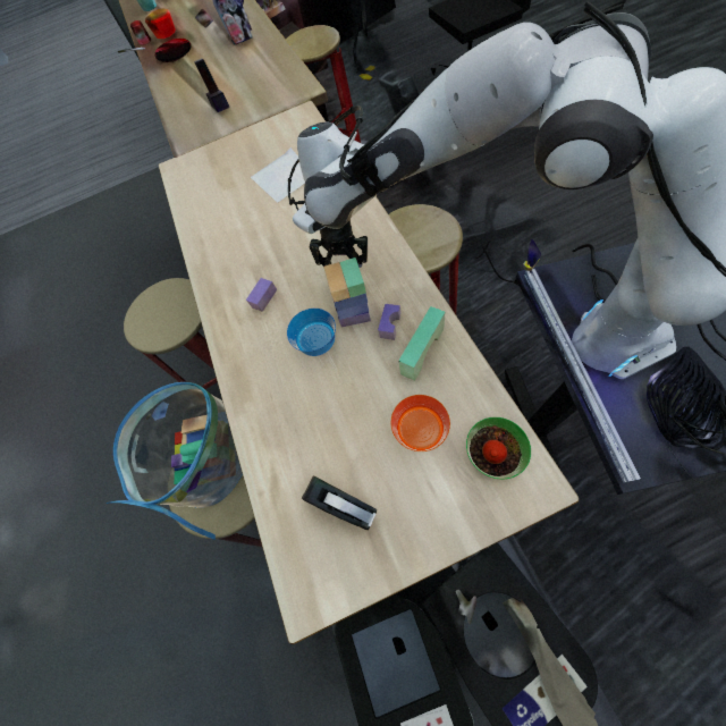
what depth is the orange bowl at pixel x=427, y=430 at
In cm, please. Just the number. 80.3
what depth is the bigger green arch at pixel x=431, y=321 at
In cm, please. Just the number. 83.0
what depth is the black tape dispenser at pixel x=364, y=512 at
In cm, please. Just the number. 69.4
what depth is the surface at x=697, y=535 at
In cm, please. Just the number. 147.0
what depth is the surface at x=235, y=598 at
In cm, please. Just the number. 161.8
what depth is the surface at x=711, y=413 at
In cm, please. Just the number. 83.2
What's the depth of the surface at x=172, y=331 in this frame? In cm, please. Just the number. 141.4
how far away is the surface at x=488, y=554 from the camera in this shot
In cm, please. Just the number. 109.9
